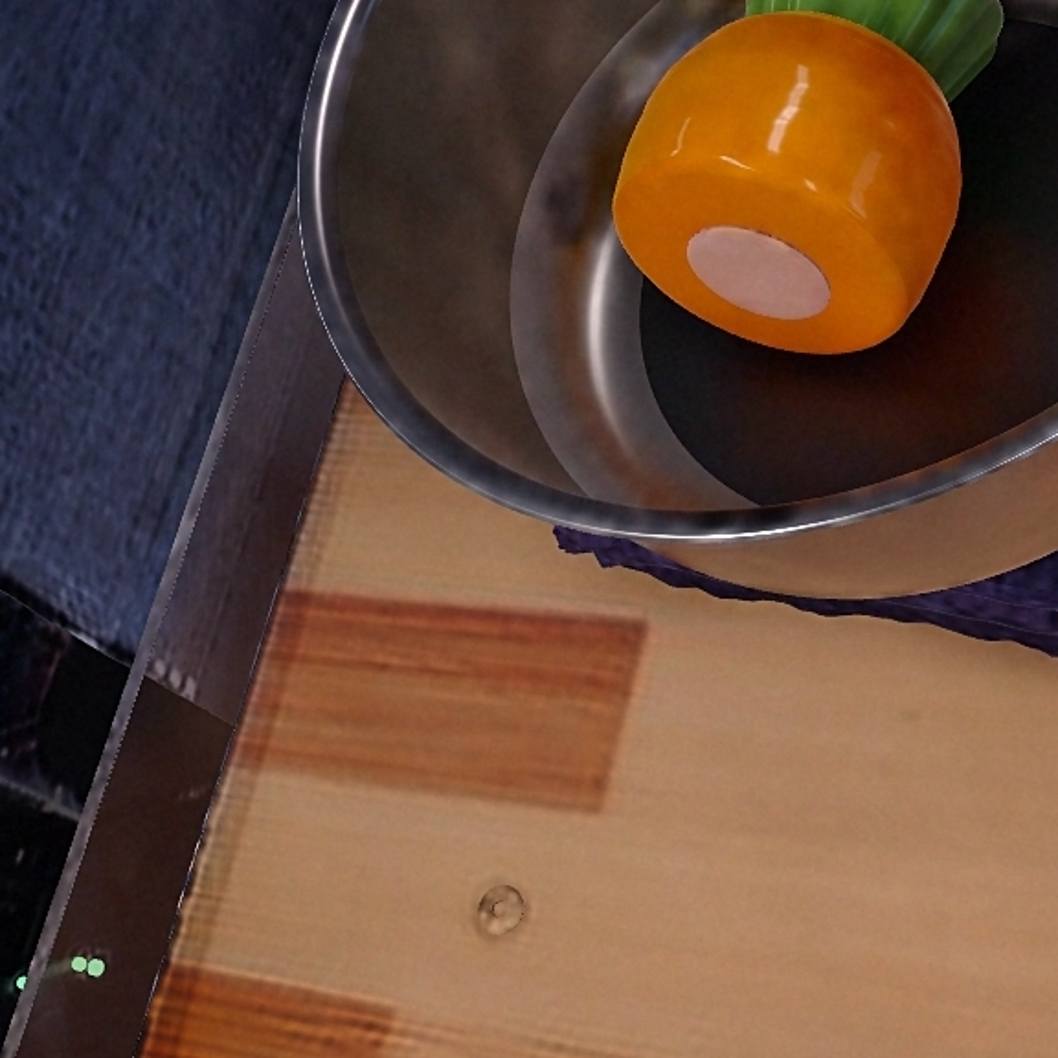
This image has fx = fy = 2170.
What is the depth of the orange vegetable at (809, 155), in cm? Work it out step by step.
True size ≈ 3.6 cm
Edges: (642, 115), (960, 192)
Size in the image = √((960 − 642)² + (192 − 115)²) = 327 px
Depth = focal length × true size ÷ size in the image = 2170 × 3.6 ÷ 327 = 23.9 cm
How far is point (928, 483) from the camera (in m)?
0.193
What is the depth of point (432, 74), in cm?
25.8
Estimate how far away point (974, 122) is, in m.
0.266
